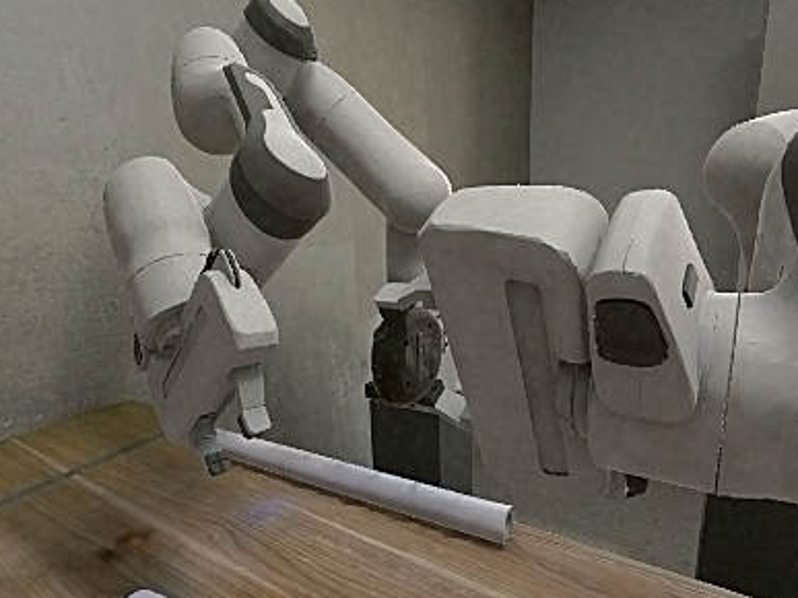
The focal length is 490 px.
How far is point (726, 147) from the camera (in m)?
0.52
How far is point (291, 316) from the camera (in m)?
1.35
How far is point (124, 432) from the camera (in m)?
0.83
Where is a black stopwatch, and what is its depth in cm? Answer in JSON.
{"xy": [401, 343], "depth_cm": 28.9}
